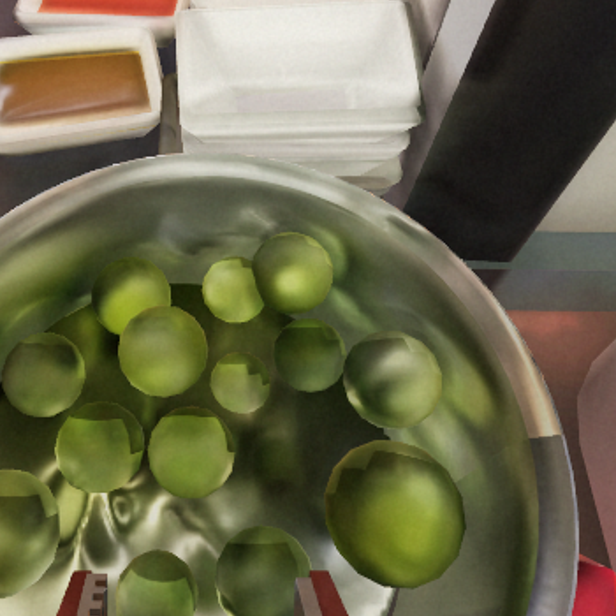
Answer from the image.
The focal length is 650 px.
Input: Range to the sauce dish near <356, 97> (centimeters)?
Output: Approx. 23.7 centimeters.
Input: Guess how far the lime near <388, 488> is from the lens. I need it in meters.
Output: Approx. 0.163 meters.
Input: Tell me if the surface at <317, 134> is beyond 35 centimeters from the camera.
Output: No.
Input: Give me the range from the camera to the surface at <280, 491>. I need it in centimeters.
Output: Approx. 19.1 centimeters.
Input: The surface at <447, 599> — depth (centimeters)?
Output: Approx. 18.9 centimeters.
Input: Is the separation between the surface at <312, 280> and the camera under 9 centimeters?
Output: No.
